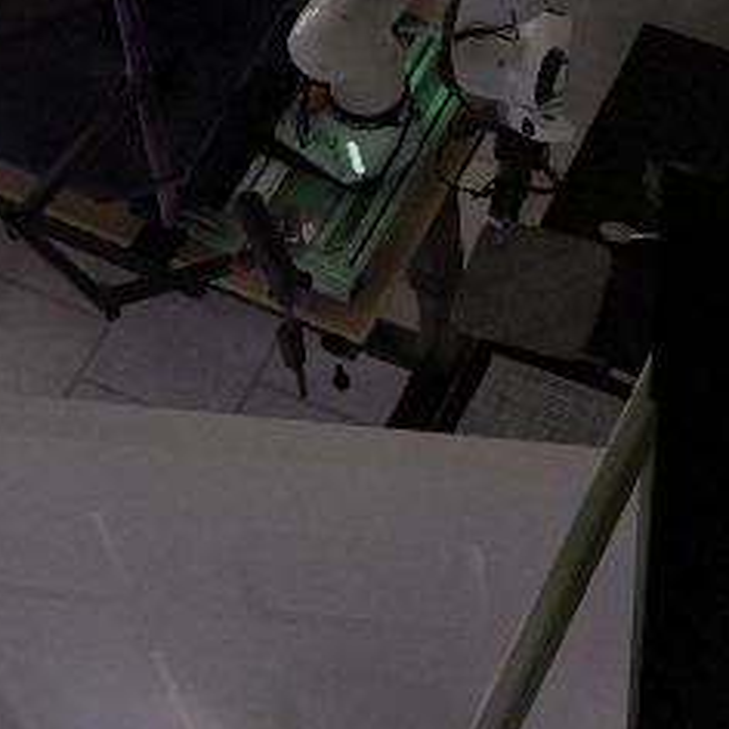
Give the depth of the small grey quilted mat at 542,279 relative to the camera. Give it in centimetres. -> Roughly 333 centimeters from the viewpoint.
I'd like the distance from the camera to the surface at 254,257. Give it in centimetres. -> It's 289 centimeters away.
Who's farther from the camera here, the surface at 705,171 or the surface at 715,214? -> The surface at 705,171, it's more distant.
